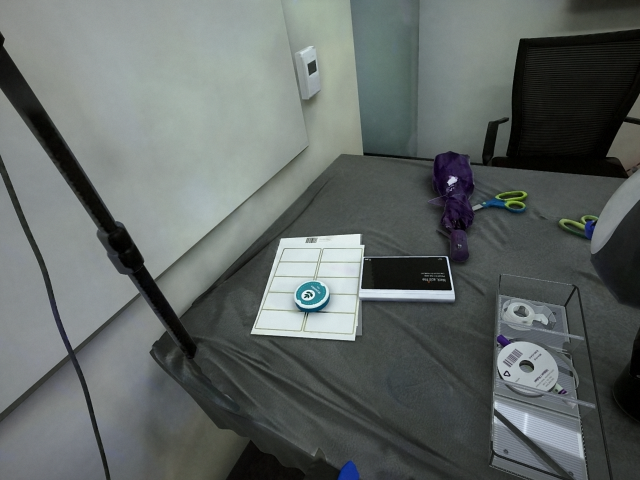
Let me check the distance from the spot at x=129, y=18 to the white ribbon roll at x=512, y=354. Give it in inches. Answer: 32.7 in.
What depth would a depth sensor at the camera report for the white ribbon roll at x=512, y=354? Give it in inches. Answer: 21.6 in.
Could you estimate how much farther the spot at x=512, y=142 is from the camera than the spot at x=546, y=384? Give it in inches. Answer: 41.3 in.
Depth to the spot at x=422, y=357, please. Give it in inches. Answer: 23.8 in.
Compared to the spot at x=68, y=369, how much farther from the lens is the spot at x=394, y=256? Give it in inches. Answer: 8.2 in.
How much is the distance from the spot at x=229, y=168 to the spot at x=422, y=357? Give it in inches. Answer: 23.2 in.
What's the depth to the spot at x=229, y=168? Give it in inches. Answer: 31.7 in.
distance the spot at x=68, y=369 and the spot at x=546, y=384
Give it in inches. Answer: 30.6 in.
